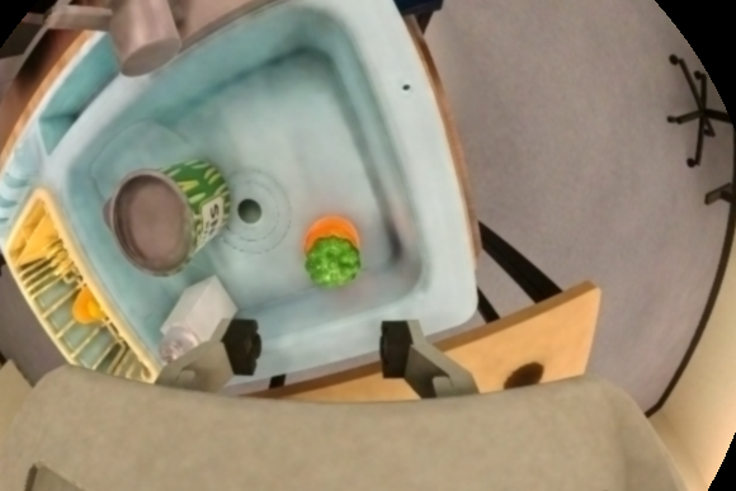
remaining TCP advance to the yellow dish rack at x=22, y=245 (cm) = 5.3
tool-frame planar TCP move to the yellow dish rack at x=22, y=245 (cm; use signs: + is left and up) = [+30.4, +3.4]
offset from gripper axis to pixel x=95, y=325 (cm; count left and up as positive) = [+26.6, -7.9]
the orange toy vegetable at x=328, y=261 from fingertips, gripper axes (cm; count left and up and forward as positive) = [-0.1, +0.8, +5.1]
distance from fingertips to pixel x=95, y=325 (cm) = 29.0
